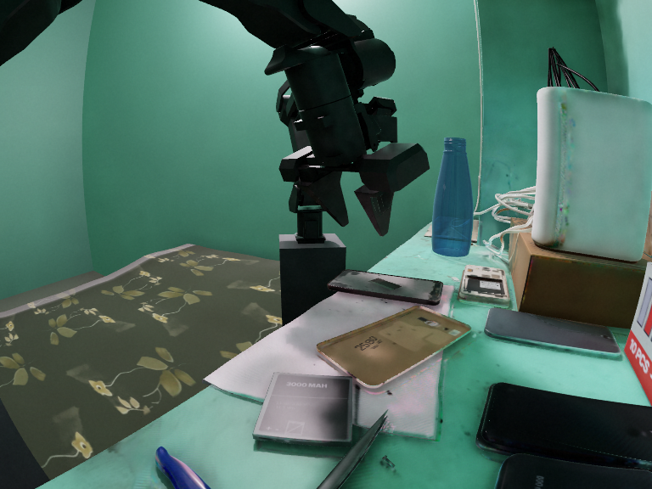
For this image, is pixel [496, 295] less than 18 cm away from the camera? (yes/no) No
Taking 30 cm as the threshold, is the blue plastic water bottle at [457, 234] beyond it from the camera? (yes/no) Yes
which is nearer, the phone battery at [289, 413] or the tan phone back cover at [378, 365] The phone battery
